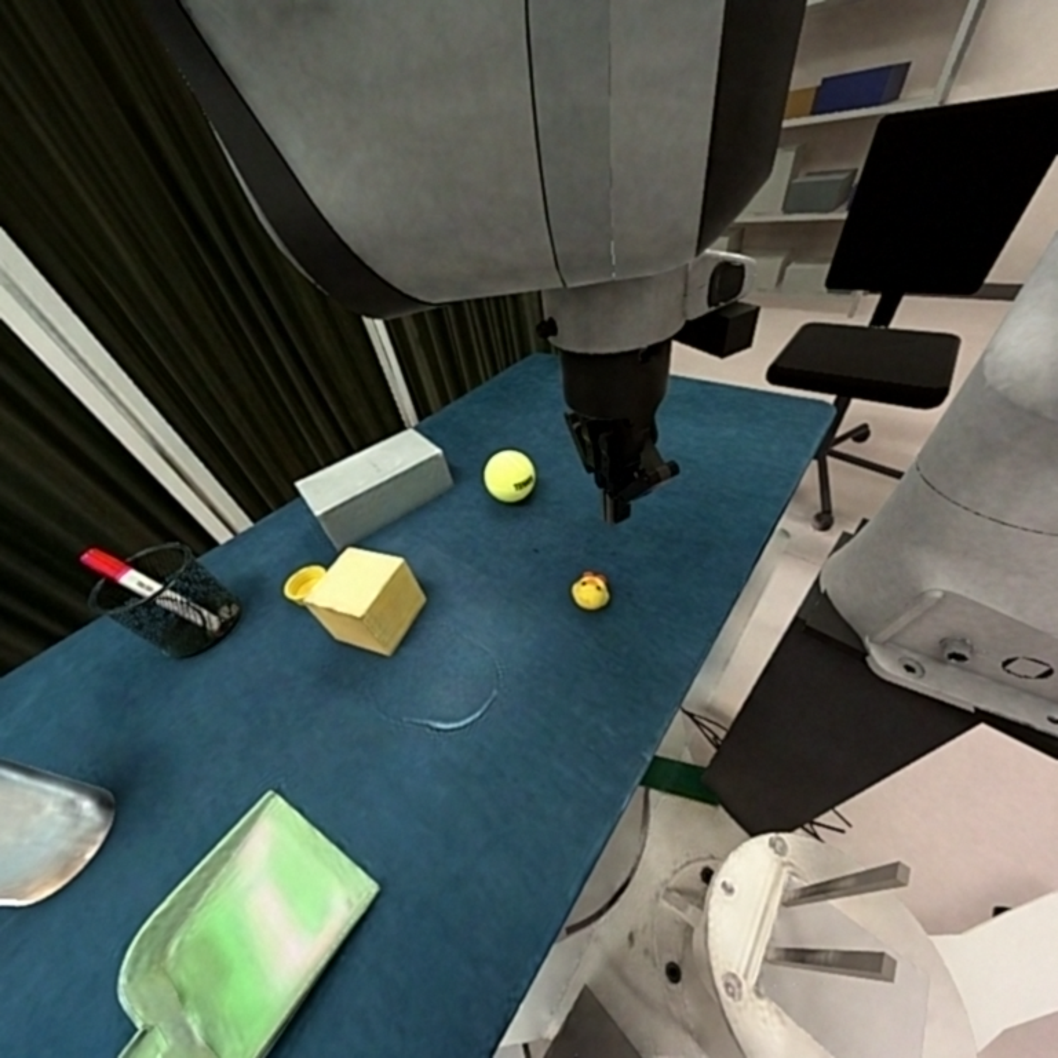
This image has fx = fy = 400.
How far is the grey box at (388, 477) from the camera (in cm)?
50.2
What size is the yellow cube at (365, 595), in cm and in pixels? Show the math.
Actual span ≈ 10.0 cm
Opposite edges: (332, 566), (406, 631)
Span in the image = sqrt((406 - 332)^2 + (631 - 566)^2) = 98 px
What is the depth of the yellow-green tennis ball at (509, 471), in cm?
50.4
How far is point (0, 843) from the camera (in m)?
0.265
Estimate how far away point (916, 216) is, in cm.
116.5
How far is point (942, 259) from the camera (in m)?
1.182
